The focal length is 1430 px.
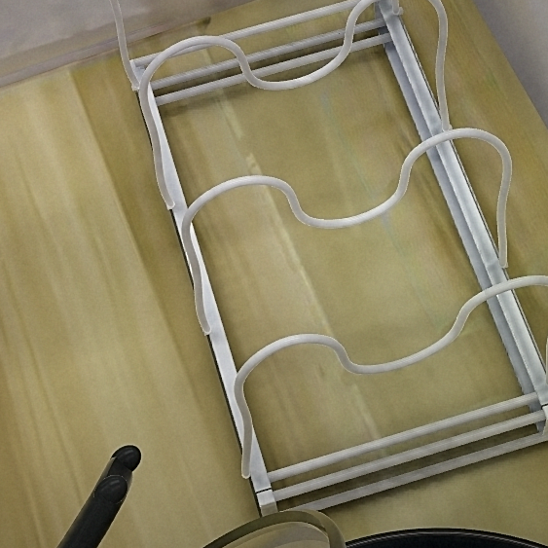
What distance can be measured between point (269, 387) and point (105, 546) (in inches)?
5.22

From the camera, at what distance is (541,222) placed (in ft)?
2.922

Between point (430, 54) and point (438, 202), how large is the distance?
0.115 meters

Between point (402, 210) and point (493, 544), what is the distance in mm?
258

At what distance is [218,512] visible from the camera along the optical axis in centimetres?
82.1

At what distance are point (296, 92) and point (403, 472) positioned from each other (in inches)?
10.76

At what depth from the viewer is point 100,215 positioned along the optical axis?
91.7cm

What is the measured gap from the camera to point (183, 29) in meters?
0.980

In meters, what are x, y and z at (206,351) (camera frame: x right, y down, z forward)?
(-0.041, 0.047, 0.868)

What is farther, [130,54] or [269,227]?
[130,54]

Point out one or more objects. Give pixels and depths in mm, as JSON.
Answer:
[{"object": "white wire dish rack", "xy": [393, 31], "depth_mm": 919}]

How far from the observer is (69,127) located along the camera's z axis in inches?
37.41

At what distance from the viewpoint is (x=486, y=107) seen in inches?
36.72

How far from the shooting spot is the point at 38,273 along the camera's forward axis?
0.901 m

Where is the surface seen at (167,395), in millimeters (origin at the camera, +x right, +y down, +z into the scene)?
(-63, 73, 856)

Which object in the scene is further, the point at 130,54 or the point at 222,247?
the point at 130,54

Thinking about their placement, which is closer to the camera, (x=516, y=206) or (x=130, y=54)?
(x=516, y=206)

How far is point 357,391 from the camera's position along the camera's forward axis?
33.39 inches
